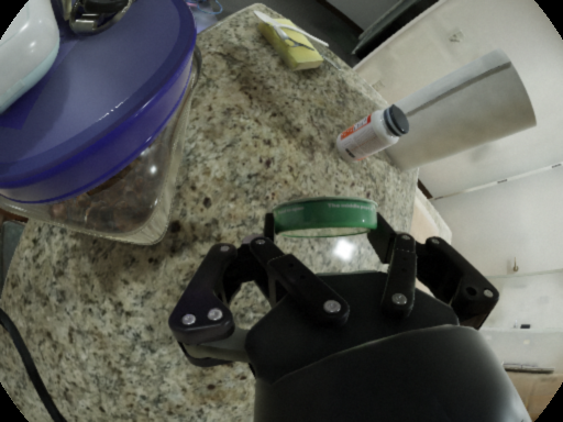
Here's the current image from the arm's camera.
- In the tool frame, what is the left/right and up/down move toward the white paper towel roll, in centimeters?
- right 22.6 cm, then up 11.2 cm
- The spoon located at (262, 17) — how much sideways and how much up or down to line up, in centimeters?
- left 6.3 cm, then up 25.9 cm
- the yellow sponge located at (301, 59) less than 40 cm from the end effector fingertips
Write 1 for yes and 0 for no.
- 1
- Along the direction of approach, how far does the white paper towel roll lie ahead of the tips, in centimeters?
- around 13.4 cm
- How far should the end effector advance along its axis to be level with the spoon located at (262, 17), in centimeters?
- around 23.4 cm
